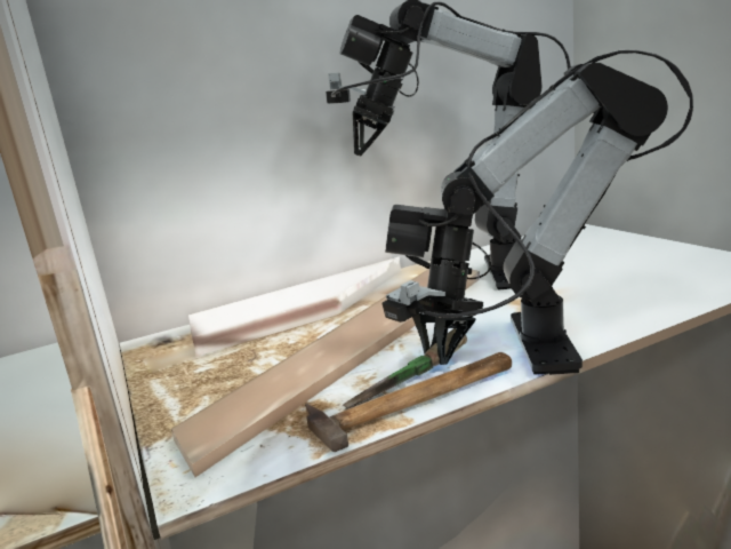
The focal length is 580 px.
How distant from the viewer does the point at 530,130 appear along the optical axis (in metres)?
0.791

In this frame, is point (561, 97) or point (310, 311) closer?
point (561, 97)

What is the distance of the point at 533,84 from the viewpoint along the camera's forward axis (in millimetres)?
1101

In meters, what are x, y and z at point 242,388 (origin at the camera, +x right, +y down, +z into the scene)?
(-0.180, 0.167, 0.854)

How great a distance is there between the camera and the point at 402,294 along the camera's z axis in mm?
807

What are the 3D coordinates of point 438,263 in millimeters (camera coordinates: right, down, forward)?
(108, -16, 867)

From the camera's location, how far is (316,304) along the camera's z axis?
1119mm

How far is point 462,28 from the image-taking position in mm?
1070

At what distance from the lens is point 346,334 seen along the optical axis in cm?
99.7

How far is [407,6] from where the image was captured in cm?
103.1

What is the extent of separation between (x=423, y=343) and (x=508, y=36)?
0.612 meters

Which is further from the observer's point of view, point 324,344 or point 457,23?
point 457,23

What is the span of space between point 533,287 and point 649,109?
27.6 cm

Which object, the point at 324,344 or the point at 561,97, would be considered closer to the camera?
the point at 561,97

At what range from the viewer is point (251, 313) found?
109.9 centimetres

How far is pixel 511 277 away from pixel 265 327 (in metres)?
0.471

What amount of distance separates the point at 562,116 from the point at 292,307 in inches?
23.13

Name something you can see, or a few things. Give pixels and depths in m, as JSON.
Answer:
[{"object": "long rectangular block", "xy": [268, 319], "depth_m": 1.081}, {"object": "chisel", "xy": [386, 383], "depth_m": 0.825}, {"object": "light wooden plank", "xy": [213, 428], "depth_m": 0.757}, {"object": "hammer", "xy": [364, 411], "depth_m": 0.753}]
